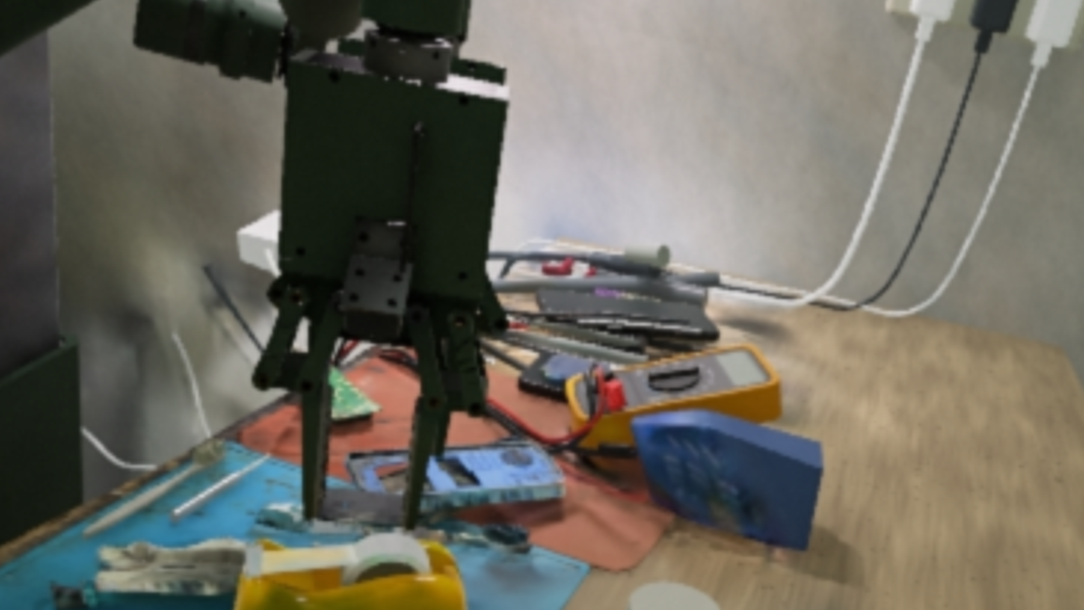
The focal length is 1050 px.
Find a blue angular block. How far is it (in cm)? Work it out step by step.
Location: (700, 463)
Opposite edges: (637, 448), (817, 499)
Apparent size = sqrt((817 - 637)^2 + (499 - 448)^2) = 187 px
Physical size: about 12.2 cm
Distance = focal length * physical size / apparent size = 1050 * 12.2 / 187 = 68.5 cm
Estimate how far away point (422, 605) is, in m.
0.481
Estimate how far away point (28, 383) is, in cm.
69.0
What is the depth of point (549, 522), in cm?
64.9
